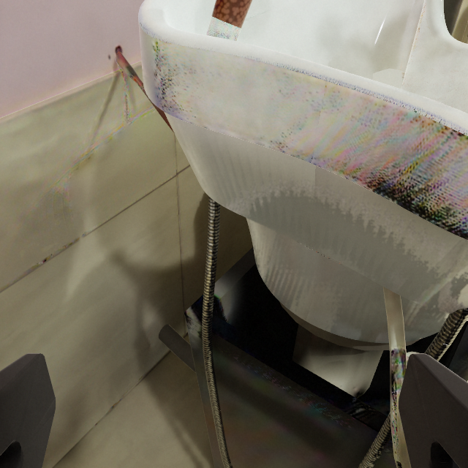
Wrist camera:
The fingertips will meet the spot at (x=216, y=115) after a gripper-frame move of 1 cm left, 3 cm down and 27 cm forward.
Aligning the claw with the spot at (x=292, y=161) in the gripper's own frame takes 4 cm right and 6 cm down.
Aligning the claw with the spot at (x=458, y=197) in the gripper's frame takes 12 cm right and 4 cm down.
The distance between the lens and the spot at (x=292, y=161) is 34 cm.
